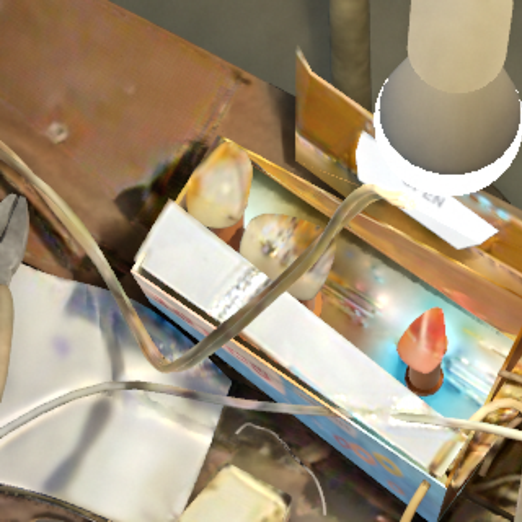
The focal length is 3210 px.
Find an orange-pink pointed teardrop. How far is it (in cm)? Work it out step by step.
Position in the image: (431, 333)
Opposite edges: (408, 326), (444, 350)
Span in the image = √((444 − 408)² + (350 − 326)²) = 43 px
Physical span ≈ 2.3 cm
Distance from the camera = focal length × physical span / span in the image = 3210 × 2.3 / 43 = 171.7 cm
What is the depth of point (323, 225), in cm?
174.0
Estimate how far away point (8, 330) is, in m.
1.685
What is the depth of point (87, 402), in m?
1.677
